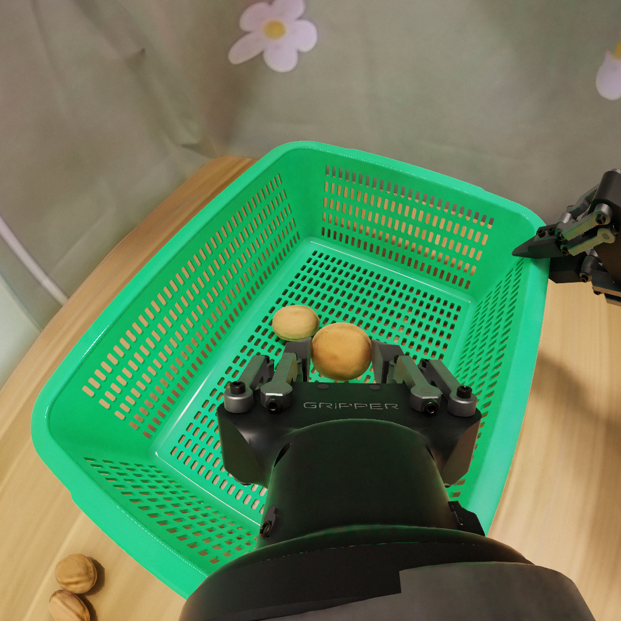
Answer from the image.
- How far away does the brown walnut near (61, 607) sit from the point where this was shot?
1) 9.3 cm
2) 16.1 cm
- 2) 16.1 cm
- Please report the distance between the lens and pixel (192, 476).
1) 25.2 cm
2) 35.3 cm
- 1) 25.2 cm
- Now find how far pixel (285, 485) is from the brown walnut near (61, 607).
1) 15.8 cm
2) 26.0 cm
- 2) 26.0 cm
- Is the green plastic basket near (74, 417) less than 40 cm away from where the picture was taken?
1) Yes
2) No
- 1) Yes
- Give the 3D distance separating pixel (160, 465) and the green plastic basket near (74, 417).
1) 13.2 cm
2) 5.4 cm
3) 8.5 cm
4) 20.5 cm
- 3) 8.5 cm
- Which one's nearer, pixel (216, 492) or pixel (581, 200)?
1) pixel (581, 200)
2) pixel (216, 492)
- 1) pixel (581, 200)
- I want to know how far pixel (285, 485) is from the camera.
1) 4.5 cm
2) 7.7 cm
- 2) 7.7 cm
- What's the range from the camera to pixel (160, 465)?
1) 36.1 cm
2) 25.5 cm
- 2) 25.5 cm
